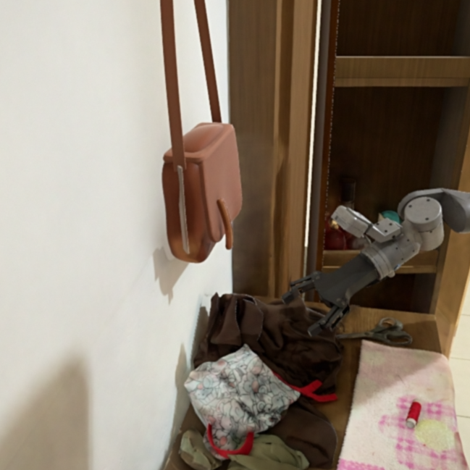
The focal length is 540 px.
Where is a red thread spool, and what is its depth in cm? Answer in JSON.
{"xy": [412, 420], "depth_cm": 87.0}
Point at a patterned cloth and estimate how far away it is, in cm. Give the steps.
Position in the image: (242, 396)
Endpoints: (229, 354), (273, 425)
Apparent span = √((273 − 229)² + (425 − 354)²) = 84 px
Real span ≈ 13.4 cm
Distance = focal length × real span / apparent span = 540 × 13.4 / 84 = 86.1 cm
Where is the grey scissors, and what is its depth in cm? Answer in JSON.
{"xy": [382, 335], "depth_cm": 108.2}
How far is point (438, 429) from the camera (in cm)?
87.3
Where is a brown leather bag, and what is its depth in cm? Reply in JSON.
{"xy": [206, 166], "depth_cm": 68.9}
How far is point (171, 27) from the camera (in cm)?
61.8
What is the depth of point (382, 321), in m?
1.127
